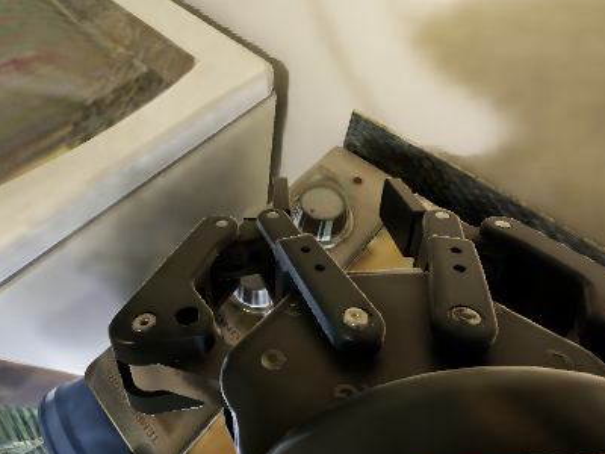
From the lens, the spot at x=21, y=170 is about 0.178 meters away.
Measured from the camera, the spot at x=129, y=117 is 0.208 meters away.
From the white microwave located at x=3, y=165 to the spot at x=515, y=68 it is 0.294 meters.
From where the picture was taken, the spot at x=236, y=303 is about 0.196 meters away.
